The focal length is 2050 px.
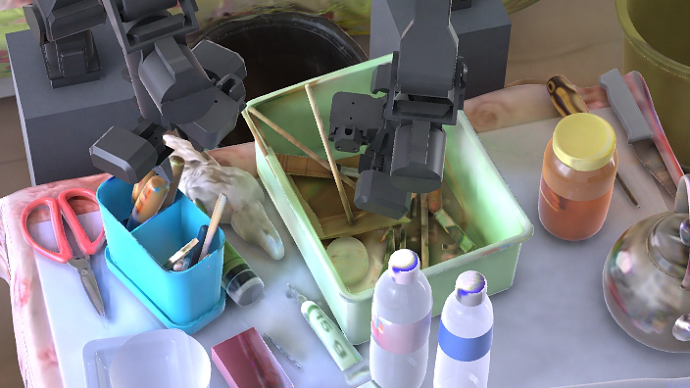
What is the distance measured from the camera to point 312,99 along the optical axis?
7.501 feet

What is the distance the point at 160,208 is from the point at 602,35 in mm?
1152

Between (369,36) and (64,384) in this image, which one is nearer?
(64,384)

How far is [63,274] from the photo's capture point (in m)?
2.384

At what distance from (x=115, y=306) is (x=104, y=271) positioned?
0.050m

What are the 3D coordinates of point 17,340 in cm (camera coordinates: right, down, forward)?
(-38.1, 17.0, 239.1)

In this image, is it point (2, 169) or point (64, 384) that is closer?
point (64, 384)

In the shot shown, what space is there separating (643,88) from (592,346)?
394mm

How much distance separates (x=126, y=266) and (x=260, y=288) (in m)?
0.154

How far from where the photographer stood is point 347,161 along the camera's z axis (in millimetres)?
2473

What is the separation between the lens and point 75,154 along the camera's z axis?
99.37 inches

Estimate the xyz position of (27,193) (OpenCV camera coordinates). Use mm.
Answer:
(-379, -1, 2455)

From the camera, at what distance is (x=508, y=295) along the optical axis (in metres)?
2.375

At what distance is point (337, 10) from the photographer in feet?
9.505

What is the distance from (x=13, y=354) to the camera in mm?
2862

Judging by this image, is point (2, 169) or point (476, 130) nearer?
point (476, 130)

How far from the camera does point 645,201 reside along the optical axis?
2.459 meters
